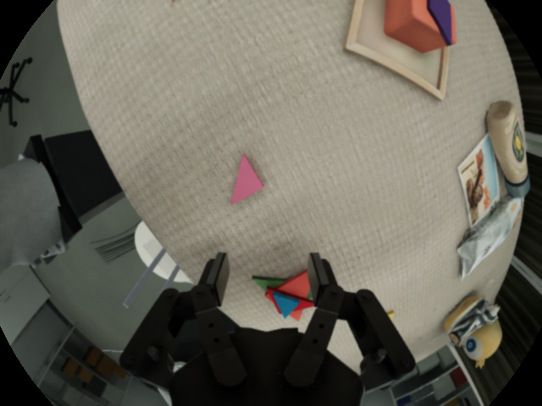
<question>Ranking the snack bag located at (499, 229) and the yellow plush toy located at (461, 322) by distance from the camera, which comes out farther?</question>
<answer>the yellow plush toy</answer>
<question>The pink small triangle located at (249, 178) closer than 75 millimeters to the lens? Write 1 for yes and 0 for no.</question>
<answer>0</answer>
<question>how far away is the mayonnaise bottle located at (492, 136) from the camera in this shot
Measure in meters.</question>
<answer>approximately 0.145 meters</answer>
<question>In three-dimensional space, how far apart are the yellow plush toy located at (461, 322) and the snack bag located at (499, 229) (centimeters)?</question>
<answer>approximately 22.7 centimeters</answer>
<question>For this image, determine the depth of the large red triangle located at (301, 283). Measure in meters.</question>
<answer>approximately 0.219 meters</answer>
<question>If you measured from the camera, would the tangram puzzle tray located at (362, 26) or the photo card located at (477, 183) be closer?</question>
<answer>the tangram puzzle tray</answer>
